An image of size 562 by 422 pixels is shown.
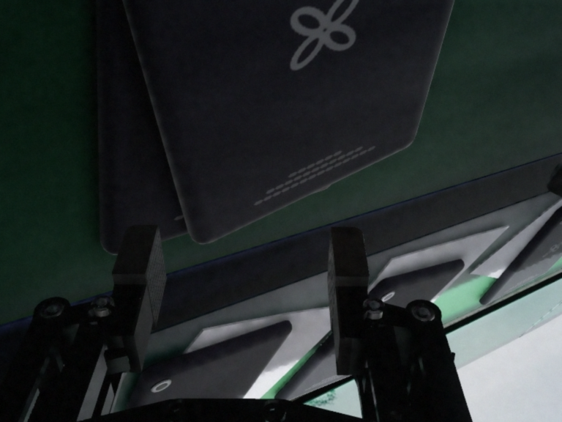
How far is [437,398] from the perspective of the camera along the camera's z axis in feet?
0.362

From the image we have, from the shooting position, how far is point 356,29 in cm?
21.1

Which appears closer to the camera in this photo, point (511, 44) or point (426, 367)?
point (426, 367)

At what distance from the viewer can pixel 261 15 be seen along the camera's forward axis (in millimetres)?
183

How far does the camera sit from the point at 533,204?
1.870 ft

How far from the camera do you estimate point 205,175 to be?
0.763 ft

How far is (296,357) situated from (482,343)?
0.634 metres

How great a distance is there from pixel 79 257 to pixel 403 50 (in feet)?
0.528

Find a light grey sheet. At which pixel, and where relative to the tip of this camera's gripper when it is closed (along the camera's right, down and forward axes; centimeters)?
(475,248), offset (19.3, 2.2, 42.6)

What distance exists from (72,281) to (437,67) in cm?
20.0

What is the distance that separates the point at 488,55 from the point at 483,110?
5.3 centimetres

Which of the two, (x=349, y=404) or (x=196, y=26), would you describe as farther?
(x=349, y=404)

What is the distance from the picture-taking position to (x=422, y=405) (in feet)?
0.367

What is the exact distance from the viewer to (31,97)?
0.188 metres

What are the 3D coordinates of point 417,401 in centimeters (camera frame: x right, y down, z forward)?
(2.5, 3.5, 11.2)

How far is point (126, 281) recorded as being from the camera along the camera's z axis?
0.453 ft

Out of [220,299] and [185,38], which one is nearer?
[185,38]

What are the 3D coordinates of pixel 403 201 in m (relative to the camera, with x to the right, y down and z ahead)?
(0.082, -0.006, 0.406)

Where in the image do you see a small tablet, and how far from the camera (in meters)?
[522, 272], 0.735 meters
